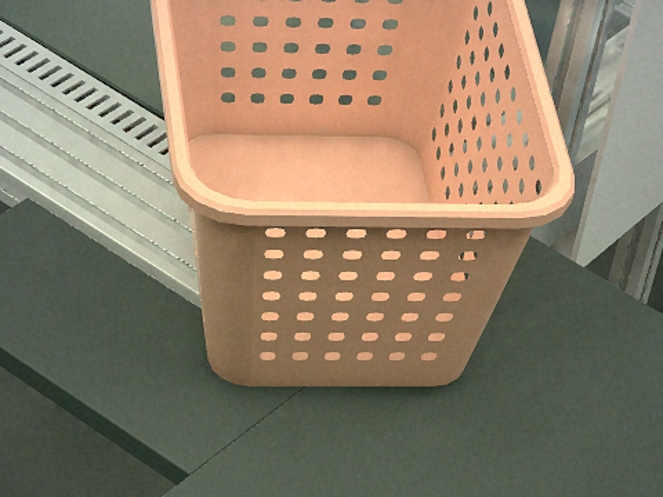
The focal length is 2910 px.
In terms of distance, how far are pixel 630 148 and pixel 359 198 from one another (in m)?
0.22

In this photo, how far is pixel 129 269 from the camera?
2016mm

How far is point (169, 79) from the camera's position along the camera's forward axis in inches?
73.93

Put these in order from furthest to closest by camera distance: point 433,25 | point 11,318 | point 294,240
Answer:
1. point 433,25
2. point 11,318
3. point 294,240

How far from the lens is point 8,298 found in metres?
1.98

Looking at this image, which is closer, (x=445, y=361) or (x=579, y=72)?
(x=445, y=361)

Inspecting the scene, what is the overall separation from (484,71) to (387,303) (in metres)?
0.22

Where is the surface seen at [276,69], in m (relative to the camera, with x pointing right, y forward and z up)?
(-0.040, 2.118, 0.130)

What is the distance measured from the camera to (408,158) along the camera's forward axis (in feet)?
7.04

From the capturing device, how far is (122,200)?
2.07 metres

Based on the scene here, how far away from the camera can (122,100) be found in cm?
216.3

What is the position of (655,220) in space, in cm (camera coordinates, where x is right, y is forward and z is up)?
(27.3, 244.6, 2.4)

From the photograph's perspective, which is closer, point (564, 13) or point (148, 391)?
point (148, 391)

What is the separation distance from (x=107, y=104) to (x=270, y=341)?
1.072 ft

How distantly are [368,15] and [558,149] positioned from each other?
28.4cm

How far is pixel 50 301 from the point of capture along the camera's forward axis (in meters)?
1.98

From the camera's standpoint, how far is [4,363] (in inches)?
76.49
